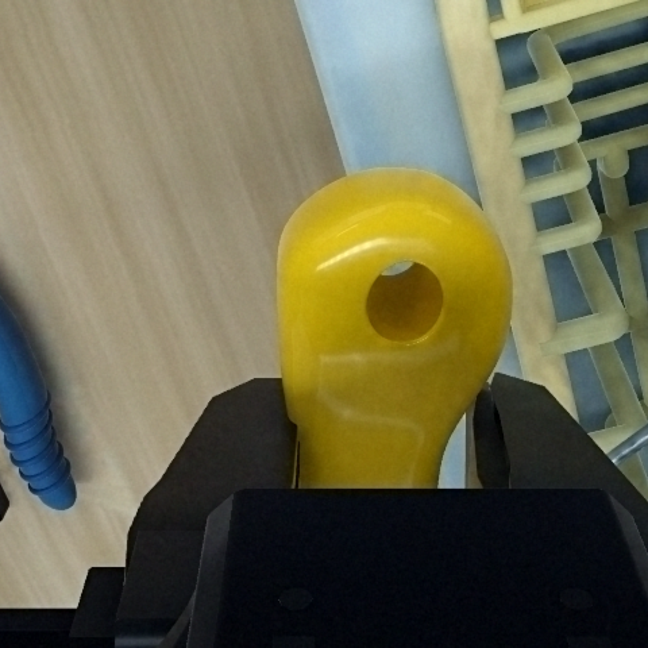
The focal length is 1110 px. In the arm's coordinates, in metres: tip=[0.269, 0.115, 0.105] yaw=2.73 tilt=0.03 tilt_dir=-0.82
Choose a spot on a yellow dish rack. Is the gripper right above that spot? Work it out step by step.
Yellow dish rack: at (490, 123)
Going straight down, the gripper lands at: (372, 255)
Error right in the image ≈ 0.019 m
Error up in the image ≈ 0.028 m
Image right, in the arm's axes = (cos(yaw), sin(yaw)) = (cos(2.73), sin(2.73)) = (-0.916, 0.400)
Image up, in the arm's axes = (-sin(yaw), cos(yaw)) = (-0.400, -0.916)
Move = error right × image right + error up × image up = 0.019 × (-0.916, 0.400) + 0.028 × (-0.400, -0.916) = (-0.029, -0.018) m
New position = tip + move = (0.269, 0.115) + (-0.029, -0.018) = (0.240, 0.097) m
Distance to move = √((-0.029)² + (-0.018)²) = 0.034 m
Lined up (within 0.02 m)? 0.034 ≥ 0.02, so no
